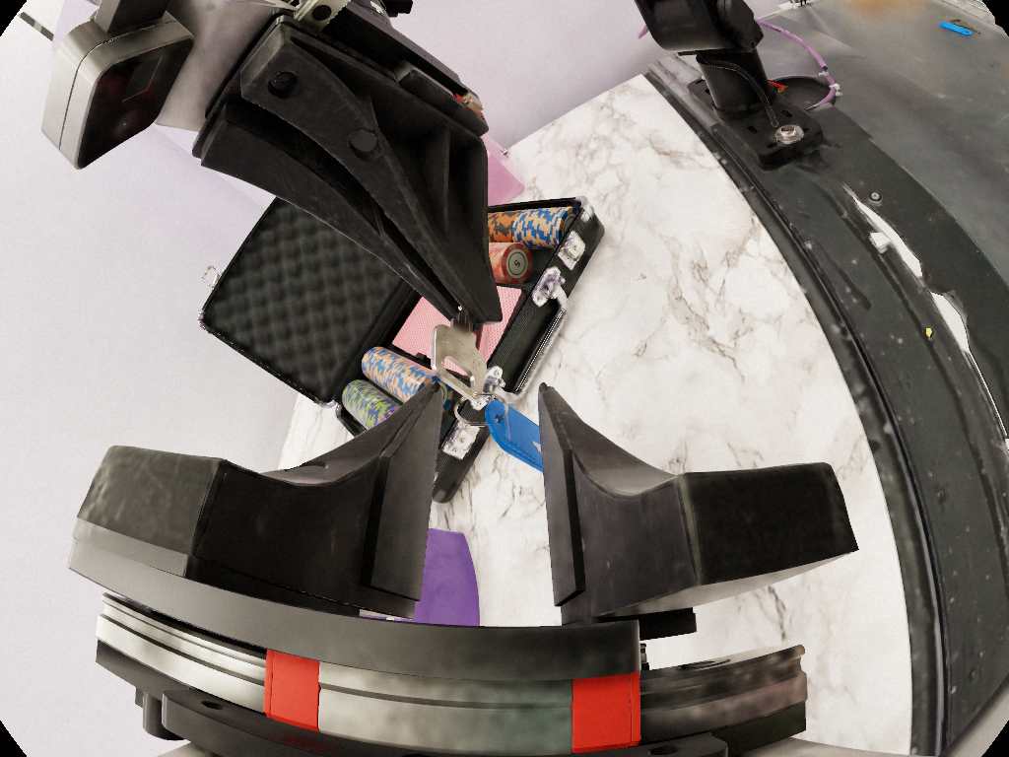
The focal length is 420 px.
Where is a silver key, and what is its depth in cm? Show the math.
Location: (454, 344)
Edges: (444, 324), (470, 400)
Size in pixels = sqrt((470 - 444)**2 + (400 - 324)**2) = 80 px
Real size ~ 2.7 cm
Distance = focal length * real size / size in pixels = 420 * 2.7 / 80 = 14.2 cm
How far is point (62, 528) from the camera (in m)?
0.298
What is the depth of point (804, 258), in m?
0.244
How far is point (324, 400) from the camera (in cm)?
45.8
